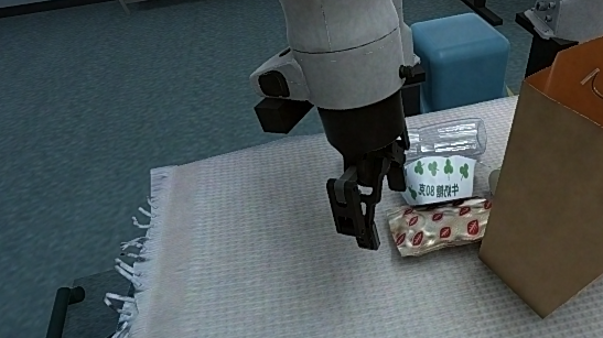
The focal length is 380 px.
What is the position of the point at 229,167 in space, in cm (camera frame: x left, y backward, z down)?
(11.3, -71.2, -0.1)

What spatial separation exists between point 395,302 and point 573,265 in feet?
0.700

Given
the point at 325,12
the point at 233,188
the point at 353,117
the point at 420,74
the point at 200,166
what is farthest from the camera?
the point at 420,74

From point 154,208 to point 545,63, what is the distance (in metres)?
0.920

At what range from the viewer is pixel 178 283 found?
0.553 m

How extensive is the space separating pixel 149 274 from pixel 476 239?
44.6 centimetres

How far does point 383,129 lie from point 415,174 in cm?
22.5

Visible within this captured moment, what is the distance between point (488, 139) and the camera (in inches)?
24.26

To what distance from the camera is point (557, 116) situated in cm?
25.2

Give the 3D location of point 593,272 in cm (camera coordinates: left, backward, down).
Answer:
(-25.3, -27.7, 9.0)

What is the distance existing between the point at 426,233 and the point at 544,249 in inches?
6.29

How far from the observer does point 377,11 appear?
0.261 metres

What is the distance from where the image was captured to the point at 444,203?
51.9 cm

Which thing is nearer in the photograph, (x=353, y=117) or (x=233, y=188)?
(x=353, y=117)

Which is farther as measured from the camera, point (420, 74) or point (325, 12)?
point (420, 74)

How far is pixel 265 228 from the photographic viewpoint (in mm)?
588

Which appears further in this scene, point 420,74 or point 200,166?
point 420,74

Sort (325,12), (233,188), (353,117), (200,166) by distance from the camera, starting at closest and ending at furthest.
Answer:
(325,12) → (353,117) → (233,188) → (200,166)

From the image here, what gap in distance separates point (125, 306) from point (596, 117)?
62.9 cm

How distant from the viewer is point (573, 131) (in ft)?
0.796

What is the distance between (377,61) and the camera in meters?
0.273

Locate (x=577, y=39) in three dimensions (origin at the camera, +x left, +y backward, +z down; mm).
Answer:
(-633, -756, -303)

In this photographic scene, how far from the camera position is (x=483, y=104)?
2.261ft
